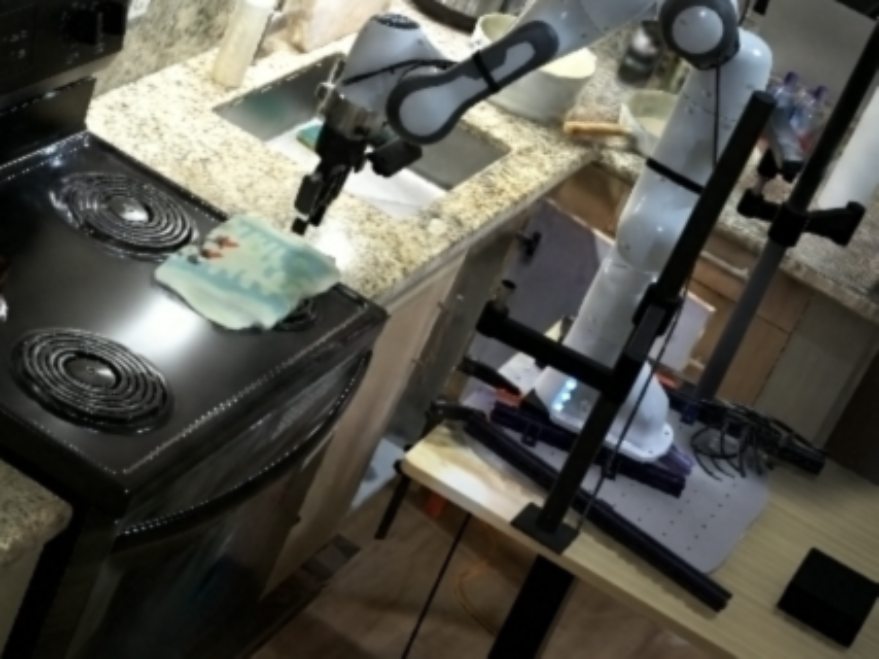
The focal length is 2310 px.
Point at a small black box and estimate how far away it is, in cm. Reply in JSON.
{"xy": [818, 577], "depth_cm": 329.4}
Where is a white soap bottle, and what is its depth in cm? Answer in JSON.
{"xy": [252, 11], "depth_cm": 398.8}
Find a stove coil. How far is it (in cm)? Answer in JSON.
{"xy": [124, 225], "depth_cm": 335.5}
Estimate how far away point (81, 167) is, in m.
3.495
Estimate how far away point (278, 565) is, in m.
4.092
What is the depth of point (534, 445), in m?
3.430
